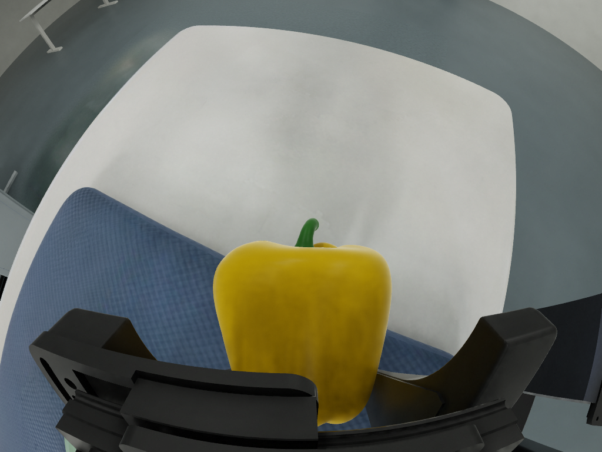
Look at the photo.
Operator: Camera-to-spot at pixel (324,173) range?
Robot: About 26.8cm from the camera.
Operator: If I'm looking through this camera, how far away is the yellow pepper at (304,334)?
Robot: Around 8.9cm.
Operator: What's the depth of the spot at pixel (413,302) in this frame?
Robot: Maybe 21.8cm.
